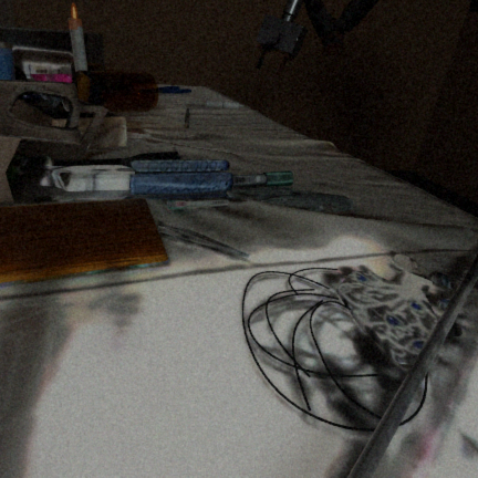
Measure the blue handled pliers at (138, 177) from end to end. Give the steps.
True size ≈ 19.5 cm
Opposite edges: (39, 177), (233, 177)
Size in the image = 233 - 39 = 194 px
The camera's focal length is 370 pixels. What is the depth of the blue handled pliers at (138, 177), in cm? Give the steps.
Depth = focal length · true size / size in the image = 370 · 19.5 / 194 = 37.2 cm
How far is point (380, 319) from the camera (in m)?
0.23
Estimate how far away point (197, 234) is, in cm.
30.7
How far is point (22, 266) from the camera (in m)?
0.25
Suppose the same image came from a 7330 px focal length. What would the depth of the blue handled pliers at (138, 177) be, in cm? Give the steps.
Depth = focal length · true size / size in the image = 7330 · 19.5 / 194 = 736.8 cm
